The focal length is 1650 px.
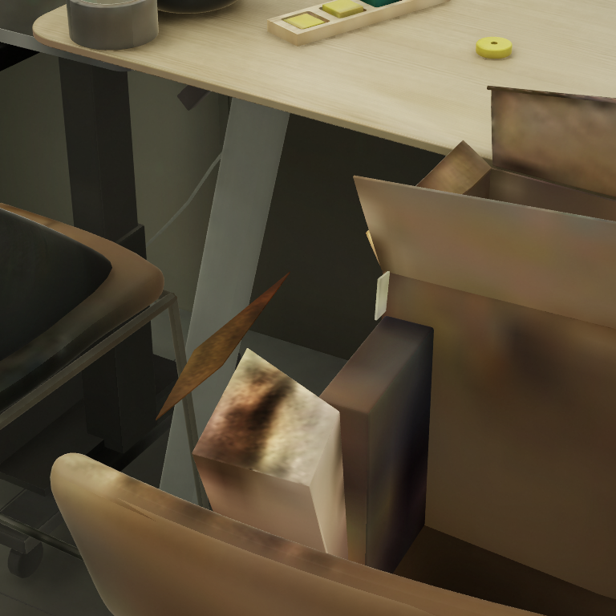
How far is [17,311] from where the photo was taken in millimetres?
1669

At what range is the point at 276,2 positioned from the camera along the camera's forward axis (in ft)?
6.019

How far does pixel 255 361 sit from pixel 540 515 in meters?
0.300

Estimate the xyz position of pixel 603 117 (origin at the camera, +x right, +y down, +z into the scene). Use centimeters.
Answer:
(25.8, -16.6, 143.7)

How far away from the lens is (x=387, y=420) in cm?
127.9

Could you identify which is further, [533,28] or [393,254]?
[533,28]

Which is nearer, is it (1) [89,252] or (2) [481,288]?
(2) [481,288]

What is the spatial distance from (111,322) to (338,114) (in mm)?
357

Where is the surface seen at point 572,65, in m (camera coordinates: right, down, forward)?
(0.269, -0.247, 1.680)

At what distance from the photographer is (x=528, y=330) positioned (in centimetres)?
129.3

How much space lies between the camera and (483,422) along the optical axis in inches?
53.69

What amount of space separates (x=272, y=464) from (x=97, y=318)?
25.27 inches

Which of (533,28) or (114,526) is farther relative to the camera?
(533,28)

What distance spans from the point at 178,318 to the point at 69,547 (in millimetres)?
512

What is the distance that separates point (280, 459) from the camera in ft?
3.740

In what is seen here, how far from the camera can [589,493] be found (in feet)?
4.380

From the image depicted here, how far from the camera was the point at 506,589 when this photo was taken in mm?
1395

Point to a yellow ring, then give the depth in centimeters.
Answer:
(499,43), 170.2 centimeters

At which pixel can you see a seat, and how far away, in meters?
[147, 280], 1.822 meters
